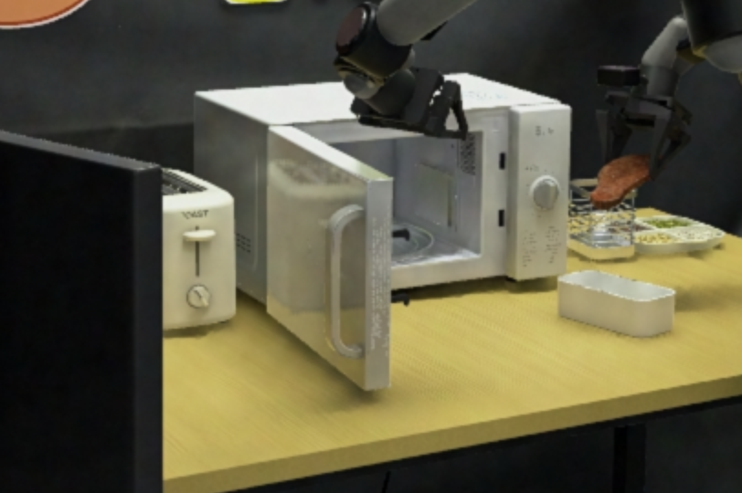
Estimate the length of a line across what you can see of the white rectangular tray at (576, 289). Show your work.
Physical size ~ 15.9 cm
Opposite edges: (557, 289), (674, 318)
Size in pixels = sqrt((674 - 557)**2 + (318 - 289)**2) = 121 px
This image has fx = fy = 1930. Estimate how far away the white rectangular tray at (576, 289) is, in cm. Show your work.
Distance = focal length * physical size / size in pixels = 1930 * 15.9 / 121 = 253.6 cm
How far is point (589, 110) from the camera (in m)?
3.232
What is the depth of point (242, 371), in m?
2.229
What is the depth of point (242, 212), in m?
2.506
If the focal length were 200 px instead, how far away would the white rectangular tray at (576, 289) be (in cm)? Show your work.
Distance = focal length * physical size / size in pixels = 200 * 15.9 / 121 = 26.3 cm
